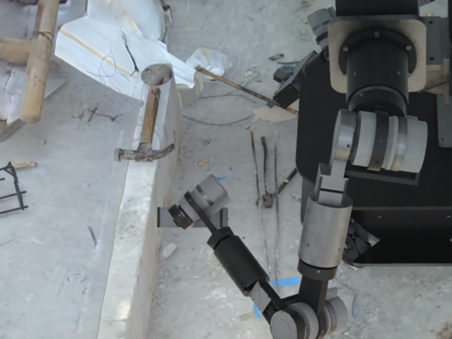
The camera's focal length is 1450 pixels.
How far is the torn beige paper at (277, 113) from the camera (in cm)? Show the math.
Physical size ≈ 10.5 cm
Endpoints: (254, 113), (294, 113)
Size in pixels = 294 - 254 = 40 px
Depth = focal length · physical size / size in pixels = 1450 · 10.5 / 40 = 380.6 cm
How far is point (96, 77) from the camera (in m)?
3.826
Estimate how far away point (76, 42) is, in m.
3.899
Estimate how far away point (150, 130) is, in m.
3.481
